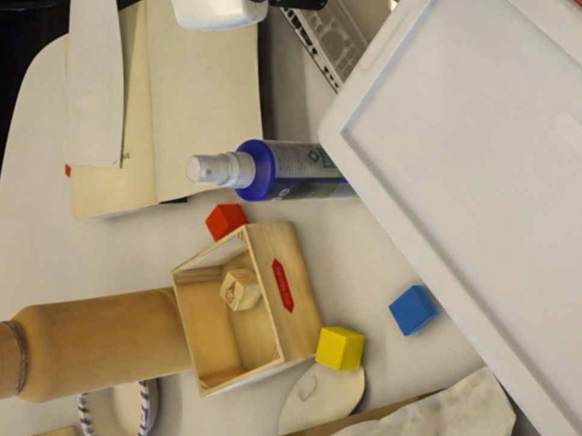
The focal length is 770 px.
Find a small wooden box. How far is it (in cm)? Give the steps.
Pixel: (283, 342)
Endpoints: (223, 237), (267, 377)
Apparent size = √((267 − 223)² + (377 − 237)²) = 147 px
Real size ≈ 13.8 cm
Distance = focal length × real size ÷ apparent size = 770 × 13.8 ÷ 147 = 72.3 cm
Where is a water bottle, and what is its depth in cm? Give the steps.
Pixel: (114, 349)
Endpoints: (84, 299), (104, 388)
Apparent size = √((104 − 84)² + (388 − 299)²) = 91 px
Real size ≈ 8.9 cm
Distance = focal length × real size ÷ apparent size = 770 × 8.9 ÷ 91 = 75.3 cm
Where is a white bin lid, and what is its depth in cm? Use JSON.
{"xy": [468, 78], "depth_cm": 51.1}
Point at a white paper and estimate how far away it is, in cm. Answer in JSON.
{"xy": [93, 112], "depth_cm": 95.9}
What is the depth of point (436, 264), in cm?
51.8
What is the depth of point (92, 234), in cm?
102.7
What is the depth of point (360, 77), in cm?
56.6
